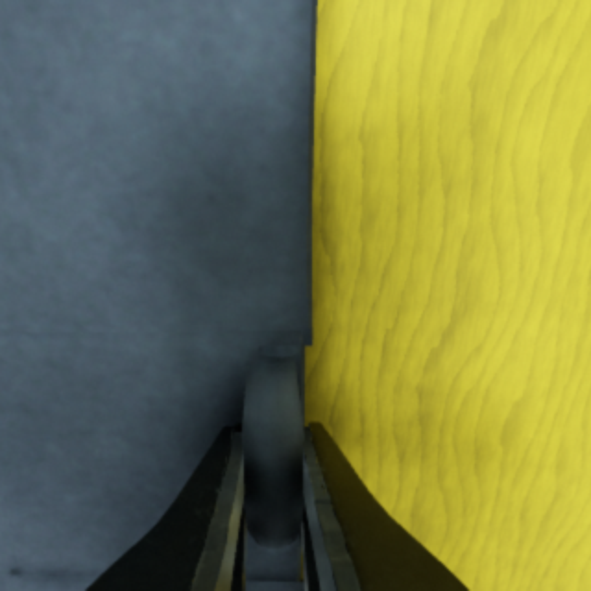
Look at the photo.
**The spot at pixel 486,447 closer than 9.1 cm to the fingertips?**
Yes.

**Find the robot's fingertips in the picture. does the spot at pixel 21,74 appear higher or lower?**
Higher.

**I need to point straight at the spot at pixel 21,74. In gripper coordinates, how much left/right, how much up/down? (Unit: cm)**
left: 4.6 and up: 7.5

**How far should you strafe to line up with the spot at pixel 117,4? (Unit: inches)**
left: 1.1

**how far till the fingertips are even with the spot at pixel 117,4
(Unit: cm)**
1.6

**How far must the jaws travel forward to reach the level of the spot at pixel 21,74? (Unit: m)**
0.014

